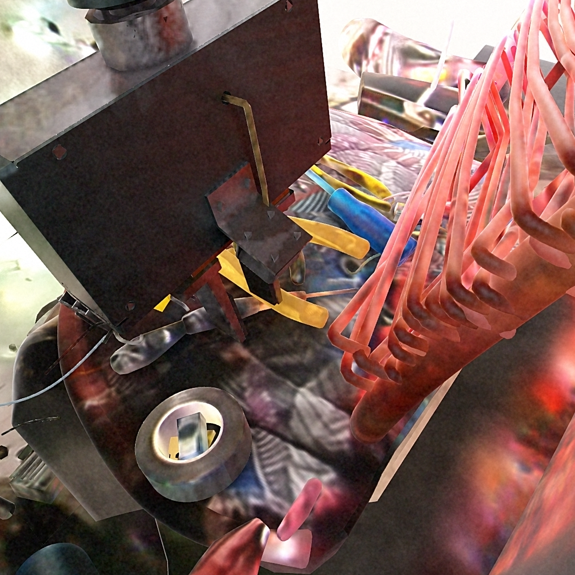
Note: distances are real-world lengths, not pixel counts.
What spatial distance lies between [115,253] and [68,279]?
2.6 cm

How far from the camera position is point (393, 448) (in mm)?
291

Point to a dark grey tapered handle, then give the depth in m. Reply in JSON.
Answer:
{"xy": [123, 360], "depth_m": 0.298}

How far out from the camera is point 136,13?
177 millimetres

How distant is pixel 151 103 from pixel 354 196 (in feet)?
0.994

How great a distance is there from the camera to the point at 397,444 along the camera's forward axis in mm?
294

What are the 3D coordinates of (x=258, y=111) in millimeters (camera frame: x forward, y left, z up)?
(202, 13, 77)

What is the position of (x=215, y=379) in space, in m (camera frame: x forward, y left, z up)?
(0.303, 0.047, -0.060)

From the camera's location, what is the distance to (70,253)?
160 millimetres

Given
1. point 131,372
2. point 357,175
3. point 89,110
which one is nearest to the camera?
point 89,110

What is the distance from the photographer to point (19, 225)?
171mm

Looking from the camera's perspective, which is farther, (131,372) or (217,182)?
(131,372)

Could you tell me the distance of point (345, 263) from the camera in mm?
391

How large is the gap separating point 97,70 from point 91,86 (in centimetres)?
1.3

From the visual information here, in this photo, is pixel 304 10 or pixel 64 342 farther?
pixel 64 342

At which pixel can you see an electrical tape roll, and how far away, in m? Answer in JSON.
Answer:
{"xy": [220, 463], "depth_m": 0.232}

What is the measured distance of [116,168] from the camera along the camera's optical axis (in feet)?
0.527

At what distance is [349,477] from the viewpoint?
0.264m

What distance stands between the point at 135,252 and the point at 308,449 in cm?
15.6
